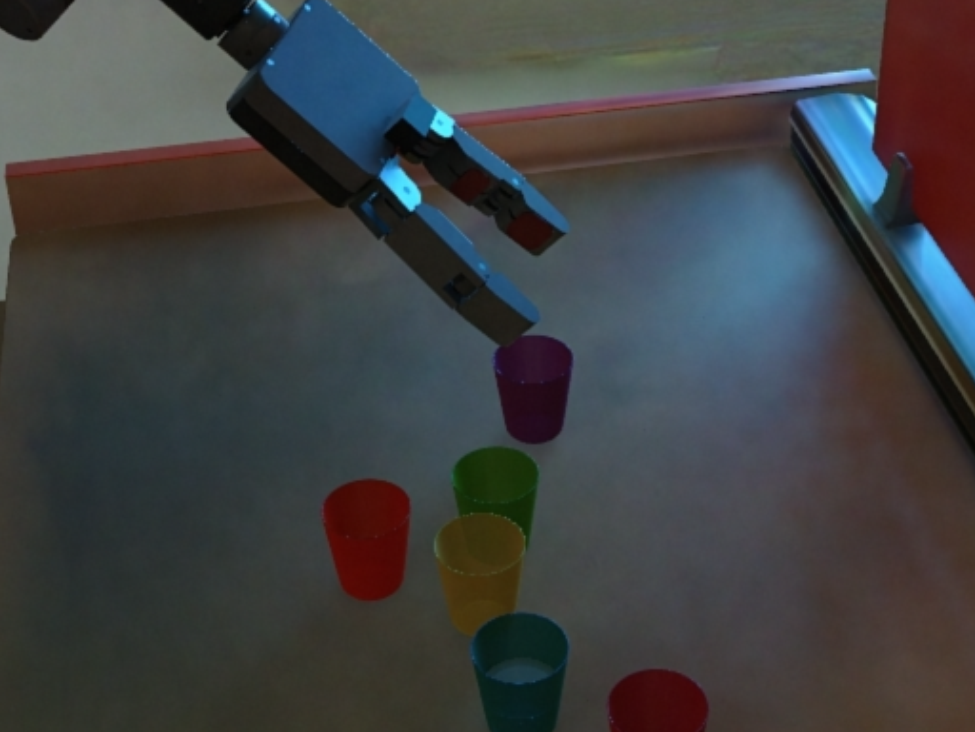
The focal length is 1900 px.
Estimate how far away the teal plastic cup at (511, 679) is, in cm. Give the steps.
Physical size ≈ 6.8 cm
Endpoints: (476, 679), (563, 679)
Size in the image = 563 - 476 = 87 px
Distance = focal length * physical size / size in the image = 1900 * 6.8 / 87 = 148.5 cm
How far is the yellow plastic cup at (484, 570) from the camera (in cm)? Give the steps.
Physical size ≈ 7.2 cm
Endpoints: (441, 582), (523, 561)
Size in the image = sqrt((523 - 441)^2 + (582 - 561)^2) = 85 px
Distance = focal length * physical size / size in the image = 1900 * 7.2 / 85 = 160.9 cm
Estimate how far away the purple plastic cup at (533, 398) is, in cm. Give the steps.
Physical size ≈ 10.4 cm
Endpoints: (533, 335), (533, 443)
Size in the image = 443 - 335 = 108 px
Distance = focal length * physical size / size in the image = 1900 * 10.4 / 108 = 183.0 cm
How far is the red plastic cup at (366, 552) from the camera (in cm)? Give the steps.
Physical size ≈ 10.4 cm
Endpoints: (366, 478), (366, 599)
Size in the image = 599 - 478 = 121 px
Distance = focal length * physical size / size in the image = 1900 * 10.4 / 121 = 163.3 cm
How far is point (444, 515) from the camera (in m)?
1.756
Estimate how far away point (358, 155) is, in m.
1.341
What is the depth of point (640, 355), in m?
1.963
